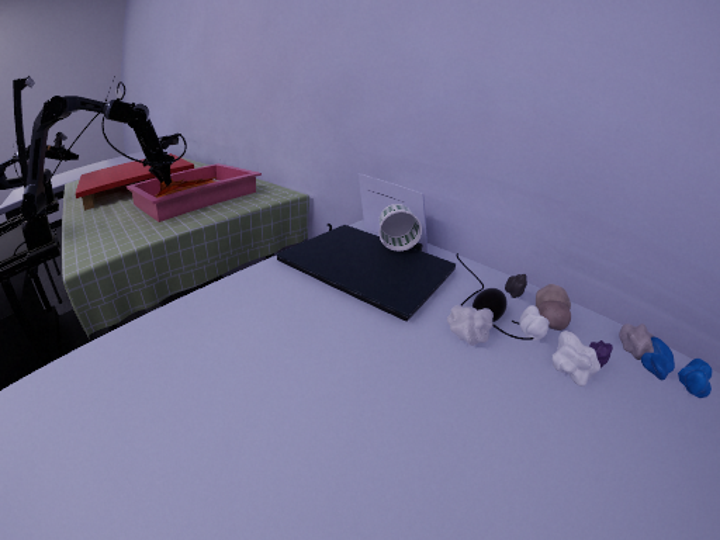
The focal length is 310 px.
Input: When you look at this picture and think about how far things are from the camera, which would you say is nearer, the laptop seen at 348,265 or the board seen at 94,177?
Output: the laptop
Input: I'd like the distance from the camera to the tub seen at 236,187. Answer in inches. Roughly is fine.
Output: around 36 inches
Input: Is the spot at 159,90 nearer to the camera than the spot at 283,155, or the other way round?
Output: the spot at 283,155
Input: Camera distance of the spot at 236,106? Answer in inches. Roughly is fine.
Output: around 44 inches
Input: Determine the distance from the tub seen at 236,187 to the spot at 349,3. Answer in inches. Roughly is fine.
Output: around 26 inches
Input: The spot at 537,239 — depth? Answer in inches. Roughly is fine.
Output: around 24 inches
Input: Length of the straight line joining the board seen at 94,177 and the spot at 94,235? Answer in inches. Roughly is fine.
Output: around 21 inches
Input: Based on this photo, what's the distance between the laptop seen at 348,265 and the spot at 242,239? Answer in inches. Roughly is fine.
Output: around 16 inches
